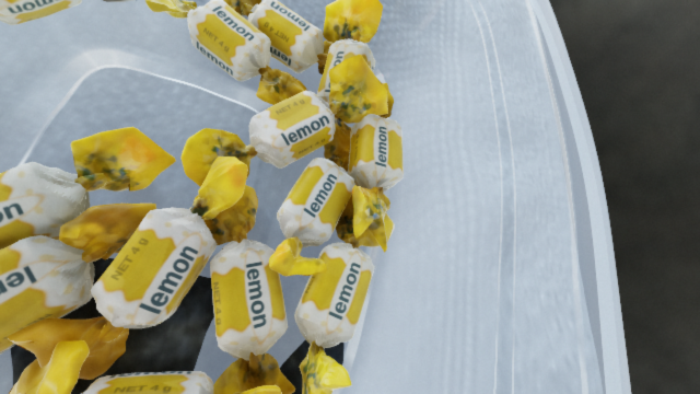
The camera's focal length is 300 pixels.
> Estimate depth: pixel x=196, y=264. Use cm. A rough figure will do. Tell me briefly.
Approximately 6 cm.
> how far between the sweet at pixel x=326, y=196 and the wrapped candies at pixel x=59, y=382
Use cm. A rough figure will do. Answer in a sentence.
It comes to 6 cm.
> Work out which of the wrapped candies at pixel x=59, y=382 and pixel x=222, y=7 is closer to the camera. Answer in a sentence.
It's the wrapped candies at pixel x=59, y=382.
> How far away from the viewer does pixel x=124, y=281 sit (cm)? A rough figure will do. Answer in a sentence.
Pixel x=124, y=281 sits about 6 cm away.
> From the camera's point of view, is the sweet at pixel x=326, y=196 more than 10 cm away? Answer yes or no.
no
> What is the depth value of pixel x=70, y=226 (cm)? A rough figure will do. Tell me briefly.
Somewhere near 6 cm.
